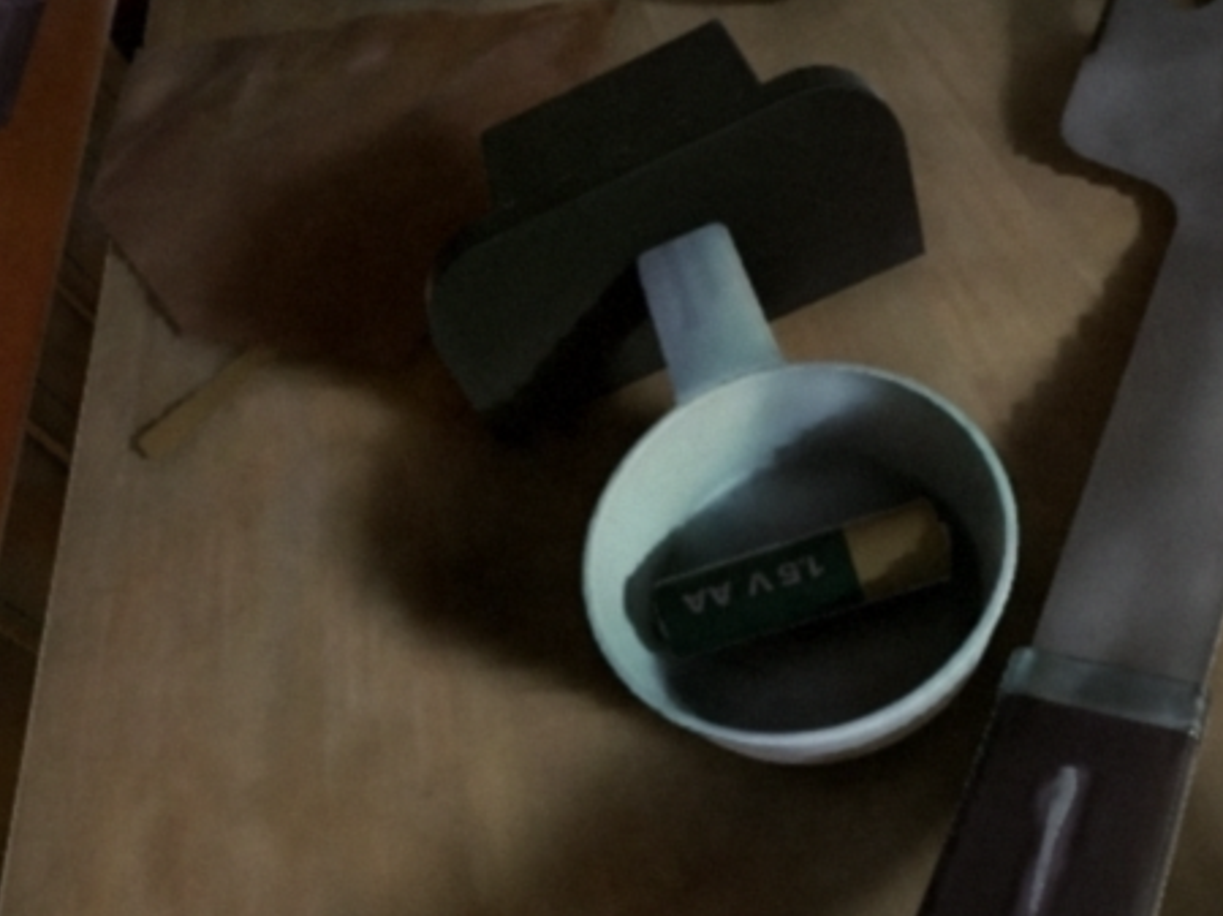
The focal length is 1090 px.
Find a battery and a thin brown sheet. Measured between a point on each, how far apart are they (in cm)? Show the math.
Battery: at (773, 572), depth ≈ 18.0 cm
Thin brown sheet: at (311, 224), depth ≈ 32.2 cm
Offset in the image plane ≈ 16.1 cm
Depth offset = 32.2 − 18.0 = 14.2 cm
Total distance = √(offset in the image plane² + depth offset²) = √(16.1² + 14.2²) = 21.5 cm
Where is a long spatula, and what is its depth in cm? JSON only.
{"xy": [1172, 506], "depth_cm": 17.6}
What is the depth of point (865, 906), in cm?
16.6
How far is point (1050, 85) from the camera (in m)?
0.251
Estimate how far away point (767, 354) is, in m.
0.195
